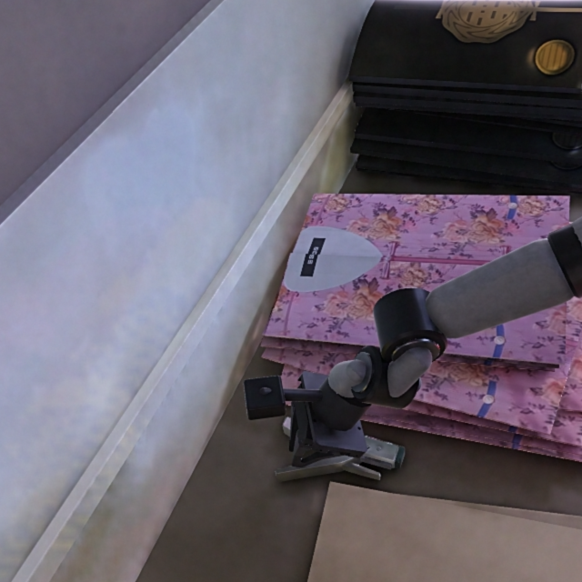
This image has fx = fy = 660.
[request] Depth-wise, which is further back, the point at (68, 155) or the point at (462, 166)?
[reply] That would be the point at (462, 166).
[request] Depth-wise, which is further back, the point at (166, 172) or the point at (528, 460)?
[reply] That would be the point at (528, 460).
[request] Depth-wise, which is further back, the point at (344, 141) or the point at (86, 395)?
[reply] That would be the point at (344, 141).
